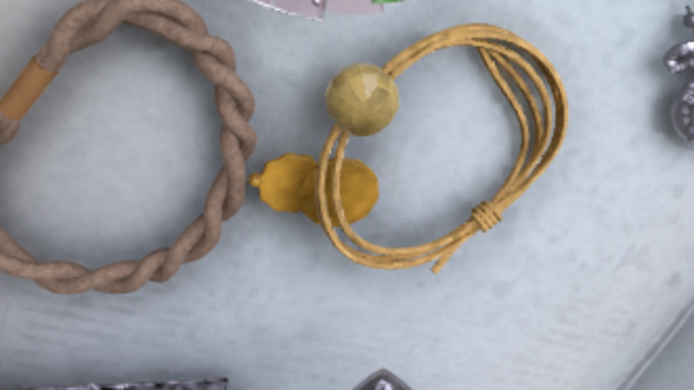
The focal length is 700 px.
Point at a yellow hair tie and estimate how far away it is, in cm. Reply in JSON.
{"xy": [351, 103], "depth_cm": 12.1}
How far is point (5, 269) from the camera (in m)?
0.131
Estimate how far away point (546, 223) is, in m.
0.165
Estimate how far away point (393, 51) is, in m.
0.133
